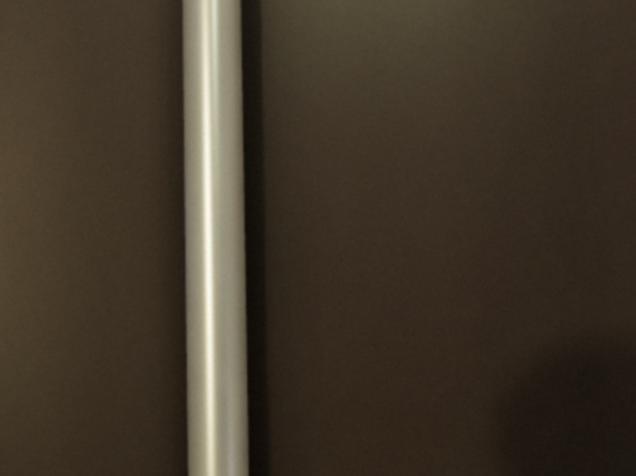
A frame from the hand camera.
In three-dimensional space, how far apart are the long straight rod at pixel (227, 398) and point (530, 288), in cm? Answer: 5.4 cm
Estimate depth: the long straight rod at pixel (227, 398). In cm, please. Answer: 17.3 cm
In this image, is point (308, 128) over 9 cm away from the camera? Answer yes or no. Answer: Yes
Tell me how far into the scene point (35, 401) sits, measured from the camera. In cm, please. Answer: 18.1 cm
Please report the distance between the lens and point (521, 247). In cm, please. Answer: 18.5 cm
Find the distance between point (308, 128) and point (128, 240). In cm, please. Answer: 3.6 cm
